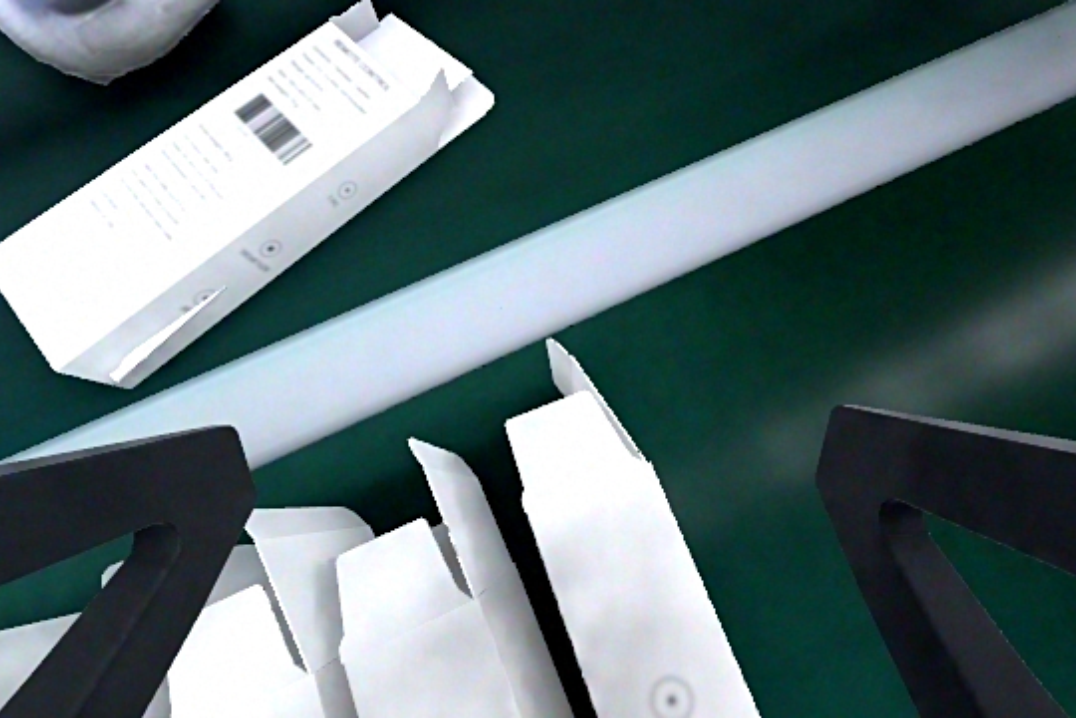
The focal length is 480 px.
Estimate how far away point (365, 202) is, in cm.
20.8
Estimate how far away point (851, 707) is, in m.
0.145
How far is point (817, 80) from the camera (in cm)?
22.6
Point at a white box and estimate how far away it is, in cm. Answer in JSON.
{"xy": [600, 495], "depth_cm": 10.5}
